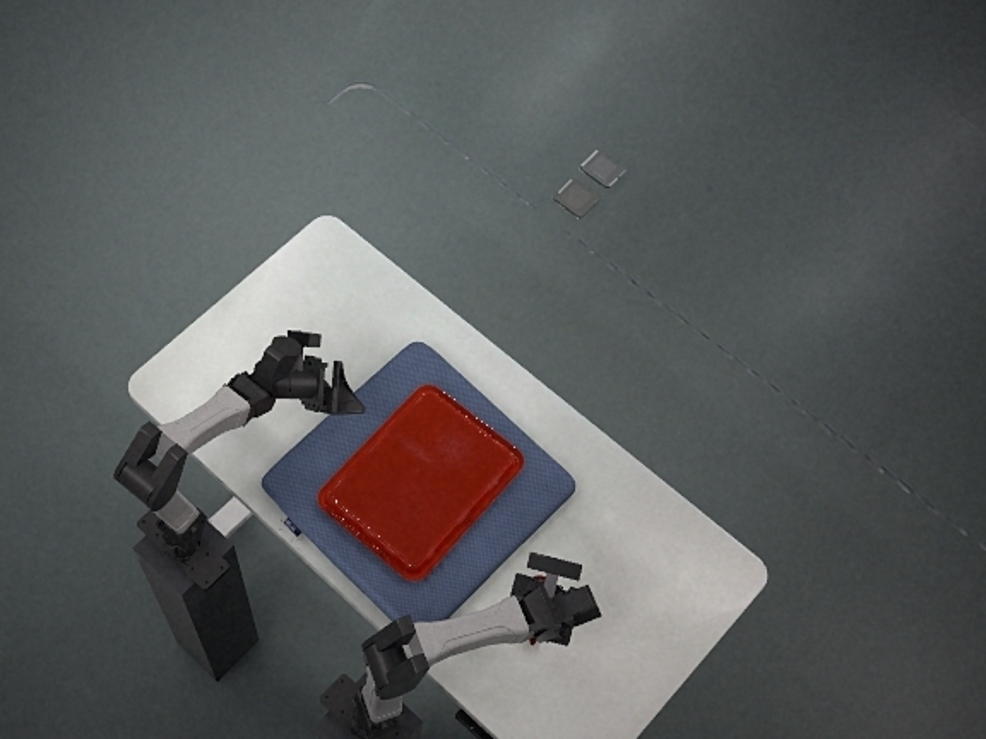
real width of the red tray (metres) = 0.34
